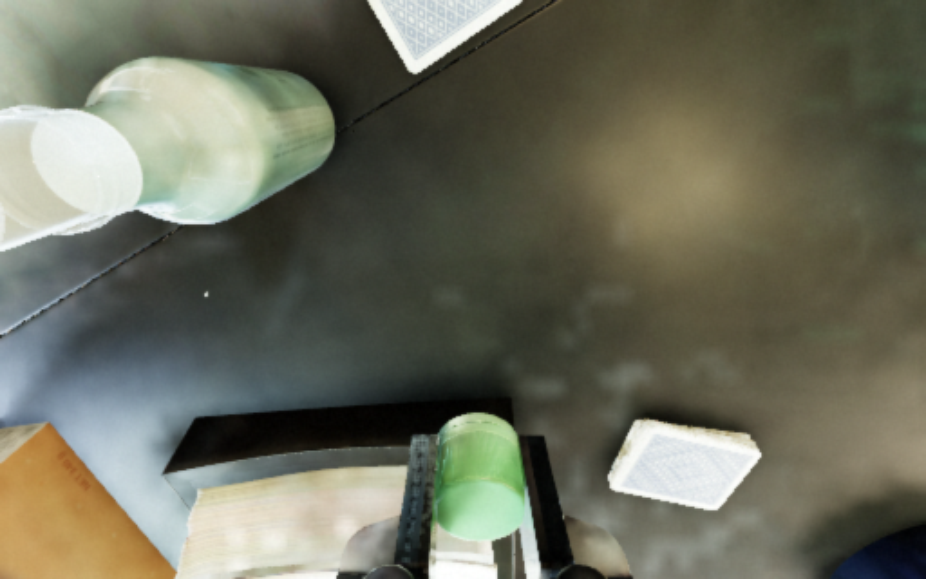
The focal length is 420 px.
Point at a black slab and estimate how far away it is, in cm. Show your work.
Position in the image: (386, 429)
Edge pixels: (162, 470), (511, 398)
Size in the image = √((511 - 162)² + (470 - 398)²) = 356 px
Real size ≈ 21.9 cm
Distance = focal length · real size / size in the image = 420 · 21.9 / 356 = 25.8 cm
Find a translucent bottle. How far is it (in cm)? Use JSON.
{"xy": [185, 154], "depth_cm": 10.7}
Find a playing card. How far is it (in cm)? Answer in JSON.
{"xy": [679, 460], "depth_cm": 29.8}
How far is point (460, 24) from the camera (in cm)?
19.5
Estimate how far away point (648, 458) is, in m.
0.296
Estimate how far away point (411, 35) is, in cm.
19.6
